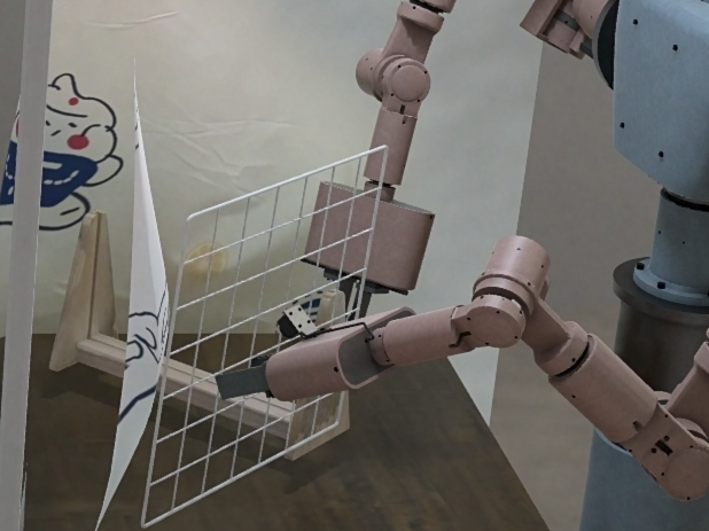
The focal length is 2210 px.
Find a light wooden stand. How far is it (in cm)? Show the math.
Pixel: (96, 318)
Endpoints: (87, 365), (103, 212)
Size in the image = sqrt((103 - 87)^2 + (365 - 212)^2) = 154 px
Actual size ≈ 19.6 cm
Depth = focal length * actual size / size in the image = 2210 * 19.6 / 154 = 281.3 cm
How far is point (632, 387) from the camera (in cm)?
219.8
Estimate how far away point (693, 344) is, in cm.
264.4
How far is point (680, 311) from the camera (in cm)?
261.8
